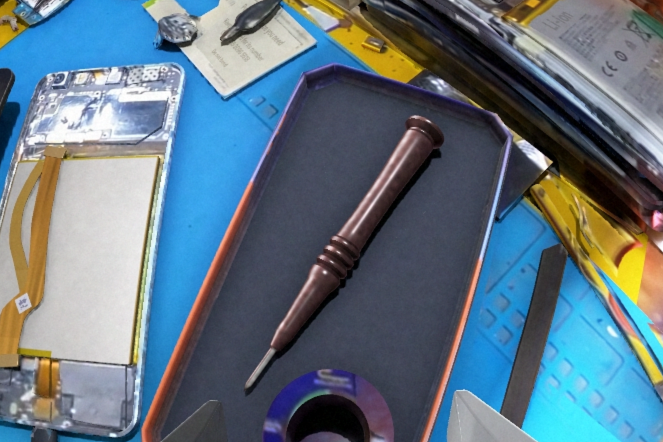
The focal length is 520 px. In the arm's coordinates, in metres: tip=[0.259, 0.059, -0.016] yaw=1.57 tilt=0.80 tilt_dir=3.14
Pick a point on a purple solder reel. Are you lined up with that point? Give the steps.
Purple solder reel: at (323, 437)
Where the gripper would land if lowered straight down: (333, 427)
Offset right in the image: about -0.004 m
Offset up in the image: about -0.003 m
Image right, in the arm's axes = (cos(yaw), sin(yaw)) = (cos(1.57), sin(1.57)) = (0.001, 1.000)
Image up, in the arm's axes = (-sin(yaw), cos(yaw)) = (-1.000, 0.001)
Move = offset right * image right + offset up * image up = -0.004 * (0.001, 1.000) + (-0.003) * (-1.000, 0.001) = (0.003, -0.004) m
New position = tip + move = (0.259, 0.059) + (0.003, -0.004) = (0.262, 0.055) m
Distance to move = sqrt(0.003^2 + (-0.004)^2) = 0.005 m
Lined up (within 0.02 m)? 0.005 < 0.02, so yes
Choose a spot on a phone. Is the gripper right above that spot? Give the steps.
Phone: at (558, 115)
Where the gripper would land if lowered straight down: (333, 427)
Offset right in the image: about 0.087 m
Offset up in the image: about 0.109 m
Image right, in the arm's axes = (cos(yaw), sin(yaw)) = (cos(1.57), sin(1.57)) = (0.001, 1.000)
Image up, in the arm's axes = (-sin(yaw), cos(yaw)) = (-1.000, 0.001)
Move = offset right * image right + offset up * image up = 0.087 * (0.001, 1.000) + 0.109 * (-1.000, 0.001) = (-0.109, 0.087) m
New position = tip + move = (0.259, 0.059) + (-0.109, 0.087) = (0.150, 0.146) m
Distance to move = sqrt((-0.109)^2 + 0.087^2) = 0.139 m
Lined up (within 0.02 m)? 0.139 >= 0.02, so no
